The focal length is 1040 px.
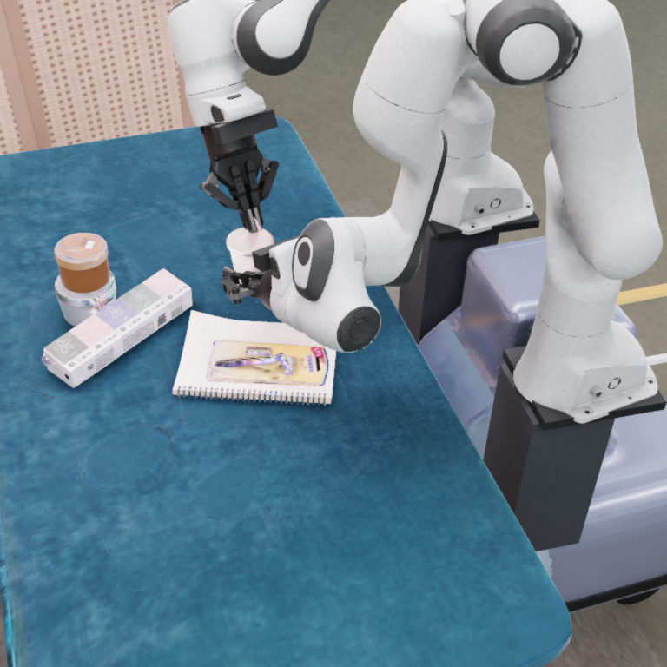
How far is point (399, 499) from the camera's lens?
57.49 inches

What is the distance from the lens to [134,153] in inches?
84.13

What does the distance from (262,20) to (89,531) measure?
2.380 feet

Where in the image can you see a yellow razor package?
(241, 358)

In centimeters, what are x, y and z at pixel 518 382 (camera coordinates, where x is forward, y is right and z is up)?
(162.0, 29.0, -7.7)

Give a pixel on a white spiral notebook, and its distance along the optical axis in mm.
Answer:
(222, 327), 1714 mm

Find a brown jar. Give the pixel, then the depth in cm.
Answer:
(102, 274), 168.0 cm

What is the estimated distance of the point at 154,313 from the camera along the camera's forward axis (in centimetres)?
169.1

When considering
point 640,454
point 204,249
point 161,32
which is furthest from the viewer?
point 161,32

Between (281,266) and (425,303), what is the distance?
2.086 feet

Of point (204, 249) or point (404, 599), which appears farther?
point (204, 249)

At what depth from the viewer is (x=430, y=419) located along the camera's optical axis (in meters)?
1.58

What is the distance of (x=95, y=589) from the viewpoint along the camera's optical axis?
1.33 m

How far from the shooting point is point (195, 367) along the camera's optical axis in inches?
64.60

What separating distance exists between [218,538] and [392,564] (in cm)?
23.7

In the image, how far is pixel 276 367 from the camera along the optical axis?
163.4cm

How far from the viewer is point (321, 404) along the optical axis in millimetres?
1600

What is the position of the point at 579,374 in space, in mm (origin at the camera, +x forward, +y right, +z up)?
(1533, 364, -61)

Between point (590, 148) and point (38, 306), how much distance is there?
0.96m

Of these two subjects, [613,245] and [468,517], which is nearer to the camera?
[613,245]
